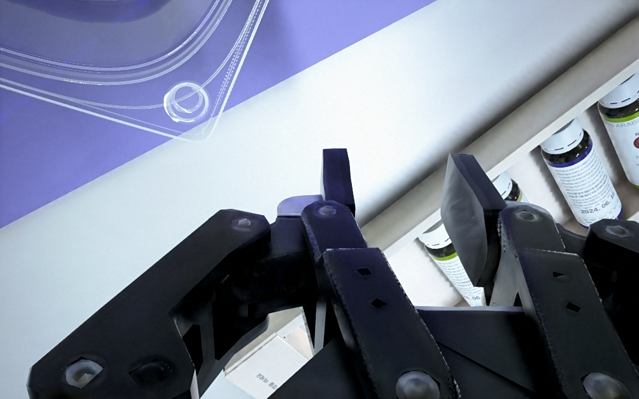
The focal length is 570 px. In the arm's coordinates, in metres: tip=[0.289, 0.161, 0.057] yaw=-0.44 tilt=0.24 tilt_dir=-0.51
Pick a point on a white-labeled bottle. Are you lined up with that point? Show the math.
White-labeled bottle: pixel (580, 184)
Going straight down, the gripper lands at: (312, 84)
Gap right in the picture ~ 0.137 m
Gap up in the picture ~ -0.051 m
Picture right, in the arm's axes = (cos(yaw), sin(yaw)) = (cos(-0.44), sin(-0.44)) = (0.905, -0.426)
Picture up, in the arm's axes = (-sin(yaw), cos(yaw)) = (0.426, 0.905)
Move = gap right * picture right + gap up * picture up = 0.137 * (0.905, -0.426) + (-0.051) * (0.426, 0.905) = (0.102, -0.105) m
Goal = tip + move = (0.289, 0.161) + (0.102, -0.105) = (0.391, 0.056) m
Distance to move = sqrt(0.102**2 + (-0.105)**2) = 0.146 m
Lined up (within 0.02 m)? 0.146 >= 0.02, so no
